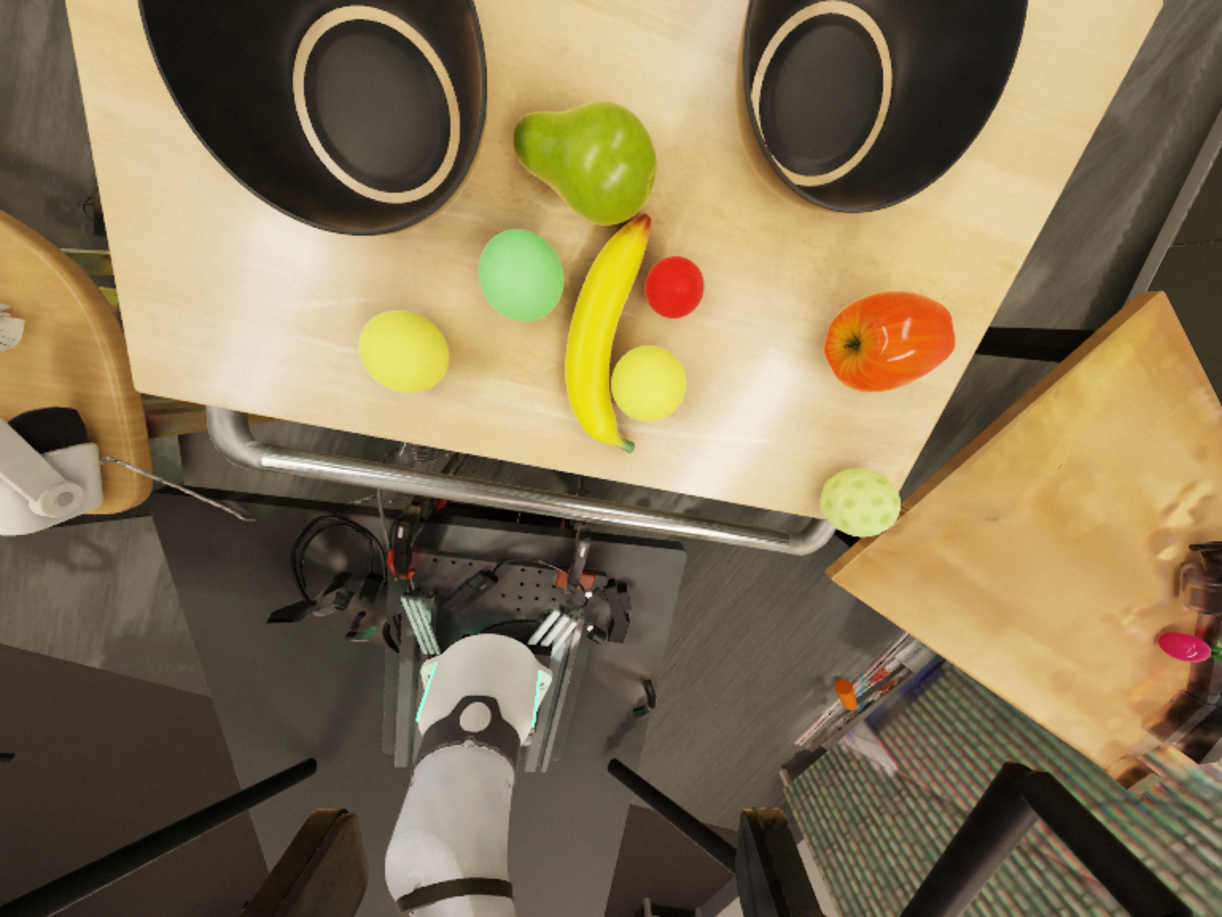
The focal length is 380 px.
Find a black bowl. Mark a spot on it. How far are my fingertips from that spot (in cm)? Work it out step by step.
Where the fingertips would meet: pixel (561, 776), depth ≈ 8.9 cm
Black bowl: pixel (834, 115), depth ≈ 27.9 cm
Ahead = object depth - fingertip depth = 27.9 - 8.9 = 19.0 cm
Right of the fingertips ≈ 17.7 cm
Down from the fingertips ≈ -32.8 cm
Straight-line distance = √(ahead² + right² + down²) = √(19.0² + 17.7² + (-32.8)²) = 41.8 cm
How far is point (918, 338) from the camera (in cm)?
26.9
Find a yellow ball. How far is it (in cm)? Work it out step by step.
Position in the image: (424, 351)
Opposite edges: (403, 310), (403, 393)
Size in the image = 393 - 310 = 83 px
Physical size ≈ 5.8 cm
Distance = focal length × physical size / size in the image = 380 × 5.8 / 83 = 26.6 cm
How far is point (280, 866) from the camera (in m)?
0.065
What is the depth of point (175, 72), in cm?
20.3
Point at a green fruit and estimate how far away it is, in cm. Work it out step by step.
Position in the image: (613, 180)
Opposite edges: (546, 111), (647, 200)
Size in the image = √((647 - 546)² + (200 - 111)²) = 135 px
Physical size ≈ 8.3 cm
Distance = focal length × physical size / size in the image = 380 × 8.3 / 135 = 23.4 cm
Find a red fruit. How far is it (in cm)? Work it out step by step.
Position in the image: (861, 355)
Opposite edges: (868, 296), (910, 382)
Size in the image = √((910 - 868)² + (382 - 296)²) = 96 px
Physical size ≈ 7.4 cm
Distance = focal length × physical size / size in the image = 380 × 7.4 / 96 = 29.3 cm
